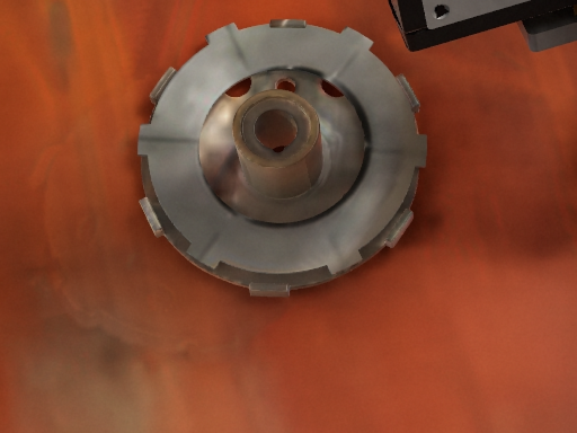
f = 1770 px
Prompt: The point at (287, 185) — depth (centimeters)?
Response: 54.0 cm

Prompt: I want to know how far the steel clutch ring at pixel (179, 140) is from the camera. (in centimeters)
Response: 55.8 cm

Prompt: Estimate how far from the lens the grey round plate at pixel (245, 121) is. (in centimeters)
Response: 53.1 cm

